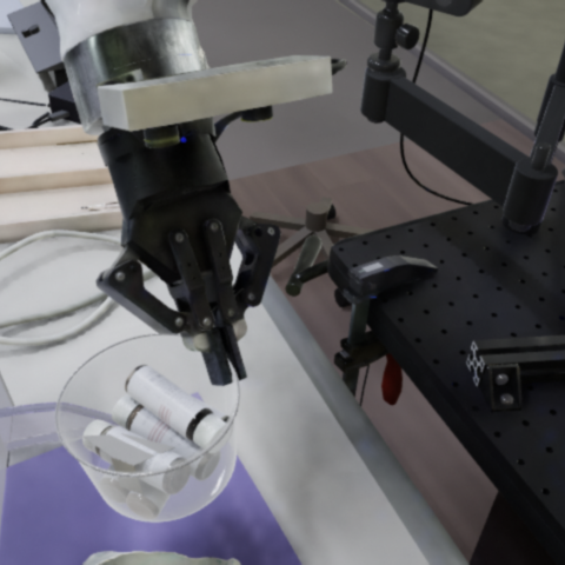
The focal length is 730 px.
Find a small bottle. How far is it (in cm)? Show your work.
Location: (173, 413)
Endpoints: (155, 415), (177, 386)
Span in pixels = √((177 - 155)² + (415 - 386)²) = 36 px
True span ≈ 2.3 cm
Distance from the camera = focal length × true span / span in pixels = 730 × 2.3 / 36 = 46.6 cm
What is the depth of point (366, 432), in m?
0.66
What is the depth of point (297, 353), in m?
0.73
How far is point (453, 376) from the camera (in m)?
0.66
